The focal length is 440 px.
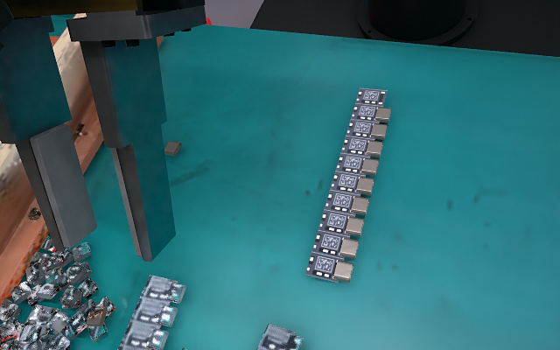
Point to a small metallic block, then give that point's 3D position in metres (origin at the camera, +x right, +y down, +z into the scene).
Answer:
(58, 325), at (-0.103, 0.070, 0.204)

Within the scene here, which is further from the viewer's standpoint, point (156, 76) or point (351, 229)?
point (351, 229)

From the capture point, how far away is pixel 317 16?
31.42 inches

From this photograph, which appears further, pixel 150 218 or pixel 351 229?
pixel 351 229

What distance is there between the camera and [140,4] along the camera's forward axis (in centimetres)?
12.1

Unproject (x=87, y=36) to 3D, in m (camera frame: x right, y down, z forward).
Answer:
(-0.055, -0.040, 0.125)

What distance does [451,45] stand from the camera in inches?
27.31

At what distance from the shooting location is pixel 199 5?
14.6cm

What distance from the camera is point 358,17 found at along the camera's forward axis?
75.5cm

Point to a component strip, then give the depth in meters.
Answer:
(159, 301), 0.202 meters

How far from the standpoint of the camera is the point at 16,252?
0.231 metres

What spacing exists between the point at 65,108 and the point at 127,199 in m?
0.050

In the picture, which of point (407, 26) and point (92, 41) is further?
point (407, 26)

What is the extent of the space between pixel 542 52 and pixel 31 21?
2.279 ft

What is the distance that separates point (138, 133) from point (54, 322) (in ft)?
0.371

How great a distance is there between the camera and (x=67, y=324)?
0.676 ft

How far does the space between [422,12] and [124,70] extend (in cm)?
61.1

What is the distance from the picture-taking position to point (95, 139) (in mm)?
262

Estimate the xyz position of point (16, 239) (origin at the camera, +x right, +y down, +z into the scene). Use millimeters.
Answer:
(-141, 34, 235)
